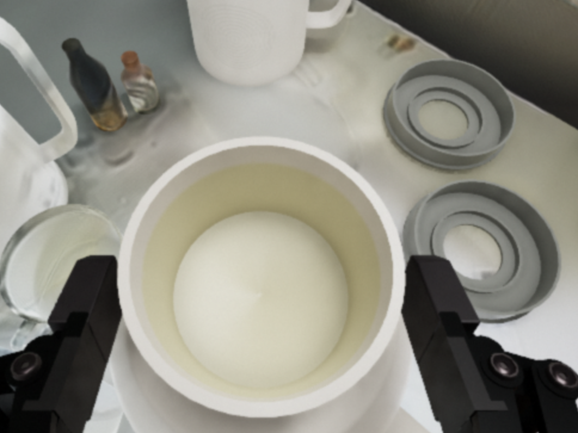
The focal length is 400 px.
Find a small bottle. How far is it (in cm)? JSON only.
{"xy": [143, 79], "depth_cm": 40.5}
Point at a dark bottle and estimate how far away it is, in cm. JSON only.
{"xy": [109, 101], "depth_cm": 40.1}
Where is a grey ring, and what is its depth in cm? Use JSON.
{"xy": [517, 296], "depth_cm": 35.7}
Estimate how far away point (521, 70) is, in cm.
46.6
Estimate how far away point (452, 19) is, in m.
0.481
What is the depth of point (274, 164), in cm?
10.7
